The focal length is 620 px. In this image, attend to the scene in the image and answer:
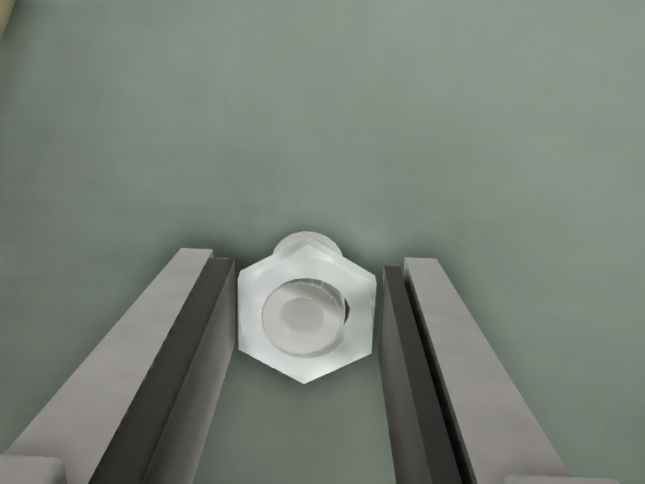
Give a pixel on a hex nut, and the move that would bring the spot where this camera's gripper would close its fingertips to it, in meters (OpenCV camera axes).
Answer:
[287,269], offset (-0.002, -0.005, -0.006)

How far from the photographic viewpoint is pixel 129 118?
8.7 centimetres

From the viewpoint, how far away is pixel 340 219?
92mm

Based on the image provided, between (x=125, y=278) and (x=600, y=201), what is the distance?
0.072 m

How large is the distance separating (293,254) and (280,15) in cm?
3.2

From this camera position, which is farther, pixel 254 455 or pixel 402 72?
pixel 254 455

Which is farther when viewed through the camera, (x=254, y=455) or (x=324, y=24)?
(x=254, y=455)

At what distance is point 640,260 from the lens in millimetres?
93

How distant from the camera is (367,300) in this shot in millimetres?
77

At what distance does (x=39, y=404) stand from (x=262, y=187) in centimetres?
5.4

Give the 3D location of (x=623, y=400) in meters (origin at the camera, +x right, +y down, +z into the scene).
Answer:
(0.049, 0.026, 0.101)

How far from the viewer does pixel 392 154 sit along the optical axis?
0.088 meters

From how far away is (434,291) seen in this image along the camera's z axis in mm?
70

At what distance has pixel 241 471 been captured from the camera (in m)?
0.108

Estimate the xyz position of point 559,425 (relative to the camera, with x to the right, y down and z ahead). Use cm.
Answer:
(4.0, 3.1, 10.3)

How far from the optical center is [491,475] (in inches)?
1.61
